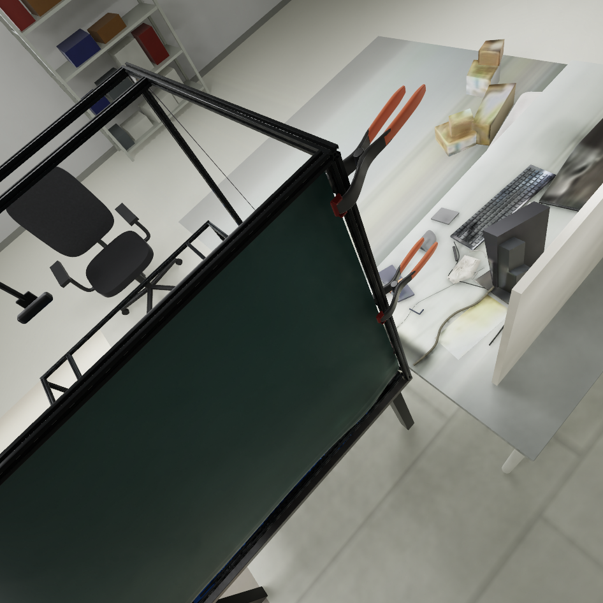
How far is the keyboard near x=512, y=200 located from point x=224, y=538?
=> The straight-line distance between the keyboard near x=512, y=200 and point x=224, y=538 is 161.7cm.
I want to know how far point x=224, y=538 is from the camera.
=> In camera coordinates, point x=224, y=538 has a depth of 105.9cm.
How far does point x=384, y=510 lie from the point of view of this shot?
=> Looking through the camera, point x=384, y=510 is about 182.1cm away.
At what distance from the camera does the crumpled wrapper near x=473, y=263 appear?
=> Seen from the camera, the crumpled wrapper near x=473, y=263 lies at a depth of 147.9cm.
Point x=329, y=271 is how far from the crumpled wrapper near x=473, y=263?
=> From the crumpled wrapper near x=473, y=263 to point x=329, y=271 it is 98.5cm.
Compute the depth of the keyboard near x=512, y=200 in camera coordinates.
=> From the look of it, the keyboard near x=512, y=200 is 156.4cm from the camera.
Camera distance of point x=99, y=572?
=> The distance between the camera and point x=99, y=572 comes out to 74.2cm.
